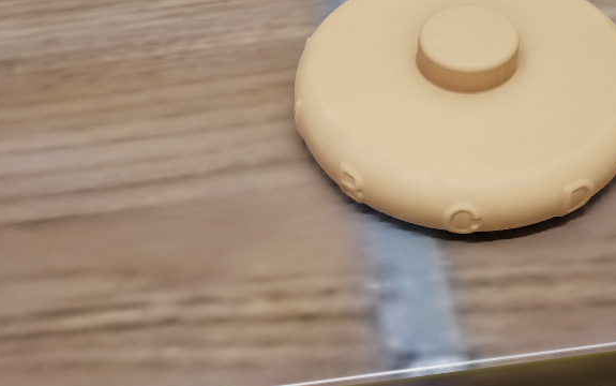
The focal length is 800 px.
Guess how far the spot at pixel (285,310) is from the lens. (Unit: m) Answer: 0.189 m.
Compute the depth of the spot at pixel (298,42) in camera coordinates. (Unit: m) Answer: 0.250 m.
Going by depth from the camera, is the spot at pixel (537,196) the nearer one relative to the spot at pixel (306,67)? Answer: Yep.
From the camera, how far is the spot at pixel (362,353) (m)? Answer: 0.181 m.
